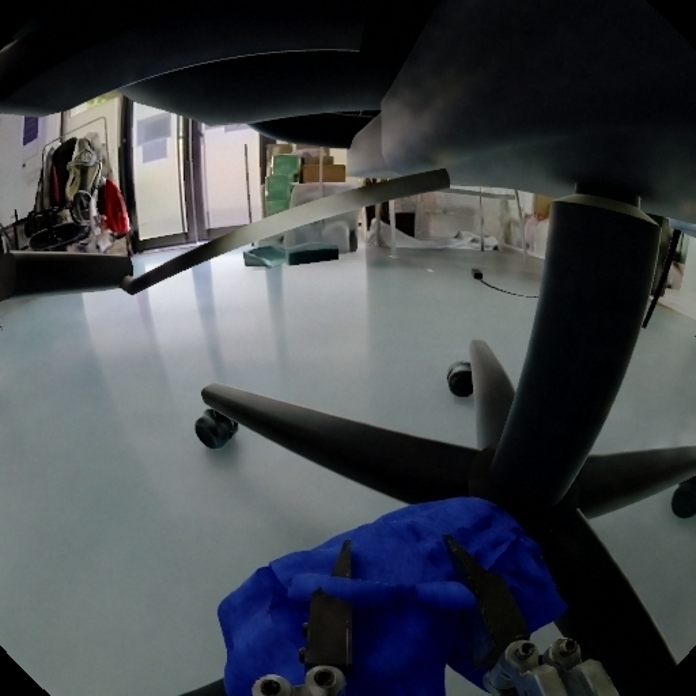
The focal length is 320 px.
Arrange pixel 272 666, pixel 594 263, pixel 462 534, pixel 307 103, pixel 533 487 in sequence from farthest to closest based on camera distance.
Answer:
1. pixel 307 103
2. pixel 533 487
3. pixel 462 534
4. pixel 594 263
5. pixel 272 666

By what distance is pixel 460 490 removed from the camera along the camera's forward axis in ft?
0.539

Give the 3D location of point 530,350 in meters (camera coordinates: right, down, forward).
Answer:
(0.082, 0.001, 0.126)

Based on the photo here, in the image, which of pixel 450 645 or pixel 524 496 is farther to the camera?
pixel 524 496

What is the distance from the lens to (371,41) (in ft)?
0.254

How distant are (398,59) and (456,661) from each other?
0.777ft

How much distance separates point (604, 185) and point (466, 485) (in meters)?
0.167

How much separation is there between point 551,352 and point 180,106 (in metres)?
0.246

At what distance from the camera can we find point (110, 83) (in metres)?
0.069

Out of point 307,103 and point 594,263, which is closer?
point 594,263

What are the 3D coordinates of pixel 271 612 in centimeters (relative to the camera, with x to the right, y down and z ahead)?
(-2.7, 9.3, 8.1)

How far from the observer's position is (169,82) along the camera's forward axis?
3.92 inches

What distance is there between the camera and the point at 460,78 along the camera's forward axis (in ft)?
0.175

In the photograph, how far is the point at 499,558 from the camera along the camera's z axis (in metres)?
0.094

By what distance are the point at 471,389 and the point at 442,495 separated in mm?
337

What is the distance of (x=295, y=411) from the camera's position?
0.271m

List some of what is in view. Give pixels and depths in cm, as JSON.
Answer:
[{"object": "upholstered chair", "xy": [676, 237], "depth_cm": 57.4}]

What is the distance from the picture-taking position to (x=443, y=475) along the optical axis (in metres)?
0.176
